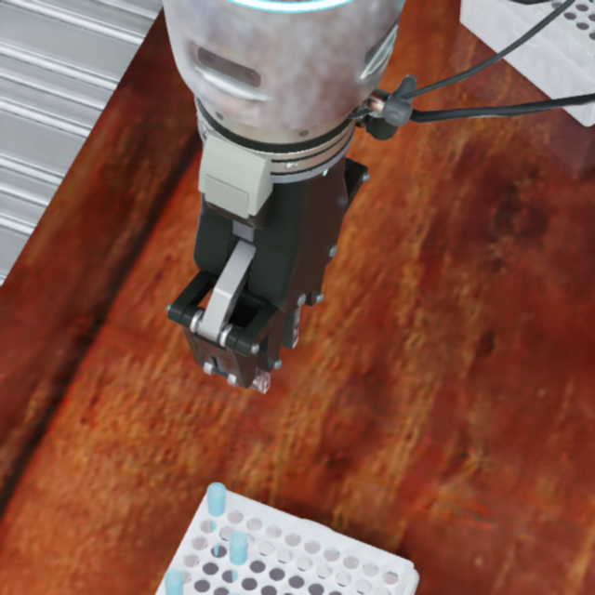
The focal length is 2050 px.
<question>the depth at the spot at pixel [393, 299]?</question>
<answer>About 118.8 cm.</answer>
<question>How far back from the lens is the spot at pixel [356, 31]?</question>
<answer>About 77.7 cm.</answer>
<question>Distance of the spot at pixel [109, 245] from the lens?</question>
<answer>About 120.0 cm.</answer>
<question>Camera distance of the spot at pixel [533, 418]?</question>
<answer>About 114.7 cm.</answer>
<question>Please verify whether the lens is less than 300 cm from the spot at pixel [492, 389]. Answer yes or no.</question>
<answer>Yes.</answer>
